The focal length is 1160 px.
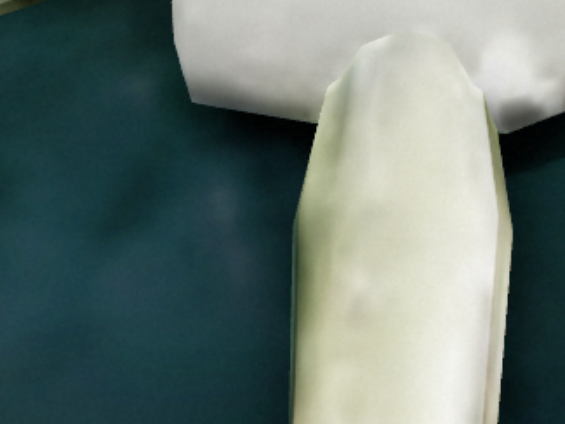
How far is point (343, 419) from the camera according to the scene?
135mm

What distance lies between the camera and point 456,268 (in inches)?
5.43

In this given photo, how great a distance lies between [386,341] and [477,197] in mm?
22

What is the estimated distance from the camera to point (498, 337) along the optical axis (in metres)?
0.143

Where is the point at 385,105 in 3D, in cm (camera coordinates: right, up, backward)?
(1.3, 1.3, -14.4)

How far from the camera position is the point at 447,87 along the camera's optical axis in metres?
0.144

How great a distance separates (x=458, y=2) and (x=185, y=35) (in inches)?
1.43

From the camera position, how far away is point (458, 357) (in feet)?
0.447

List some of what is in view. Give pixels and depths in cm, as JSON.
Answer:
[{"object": "hammer", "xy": [418, 343], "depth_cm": 13.5}]

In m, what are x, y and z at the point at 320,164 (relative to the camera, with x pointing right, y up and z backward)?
(0.005, 0.006, -0.147)

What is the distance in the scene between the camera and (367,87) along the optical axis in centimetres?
14.6

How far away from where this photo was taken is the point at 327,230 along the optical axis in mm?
142

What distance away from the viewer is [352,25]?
148 millimetres
